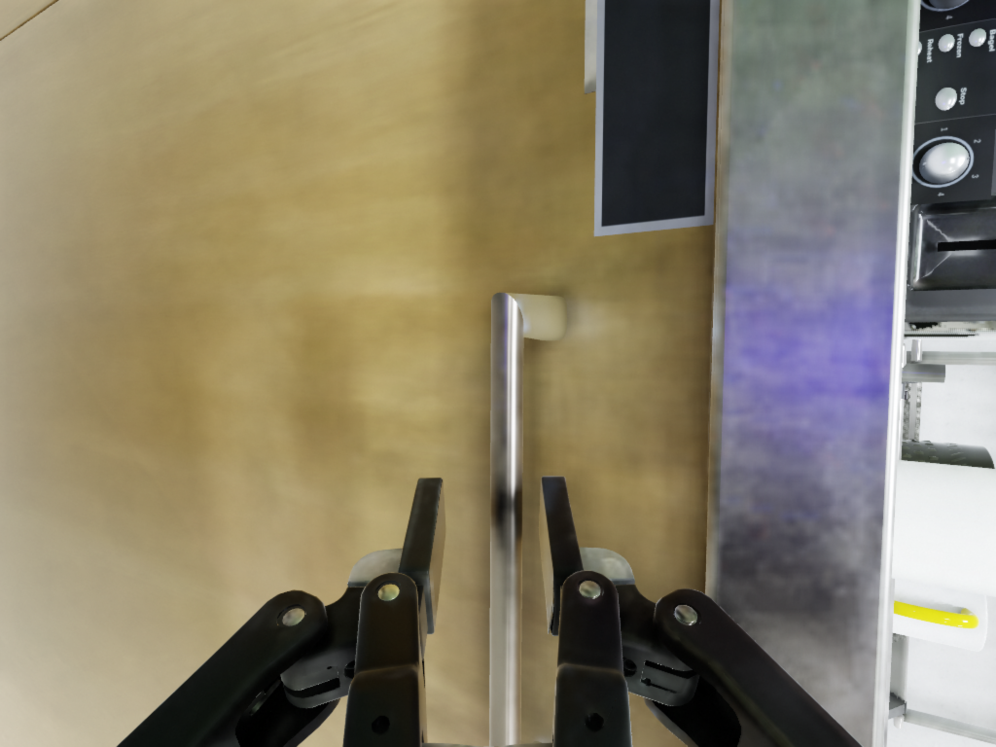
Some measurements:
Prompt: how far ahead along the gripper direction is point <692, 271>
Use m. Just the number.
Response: 0.028

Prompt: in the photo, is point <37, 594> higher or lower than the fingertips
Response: Lower

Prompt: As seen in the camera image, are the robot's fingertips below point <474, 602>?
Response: No

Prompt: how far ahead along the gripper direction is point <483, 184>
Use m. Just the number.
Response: 0.075

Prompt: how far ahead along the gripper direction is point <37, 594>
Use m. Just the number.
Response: 0.163

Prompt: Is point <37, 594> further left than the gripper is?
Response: Yes

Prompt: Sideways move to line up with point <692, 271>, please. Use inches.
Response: right: 2.3

